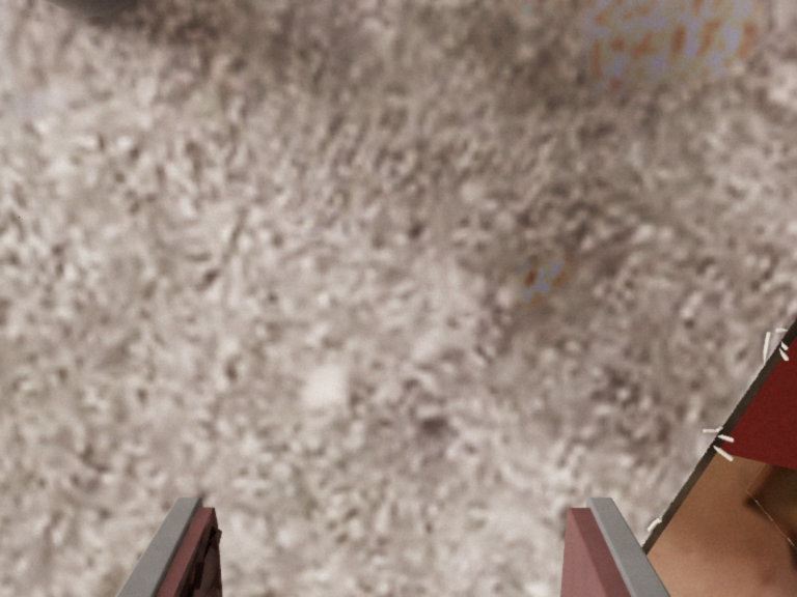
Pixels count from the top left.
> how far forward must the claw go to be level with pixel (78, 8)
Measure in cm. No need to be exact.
Roughly 5cm.
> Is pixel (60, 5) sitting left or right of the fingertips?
Going by the photo, left.
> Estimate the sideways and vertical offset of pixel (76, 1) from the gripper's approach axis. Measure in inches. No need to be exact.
You'd move 2in to the left and 3in up.
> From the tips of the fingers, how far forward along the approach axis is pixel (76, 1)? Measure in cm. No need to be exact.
4cm along the approach axis.
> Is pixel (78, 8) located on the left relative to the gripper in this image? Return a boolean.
true
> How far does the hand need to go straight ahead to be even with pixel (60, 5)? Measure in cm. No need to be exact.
4cm more.
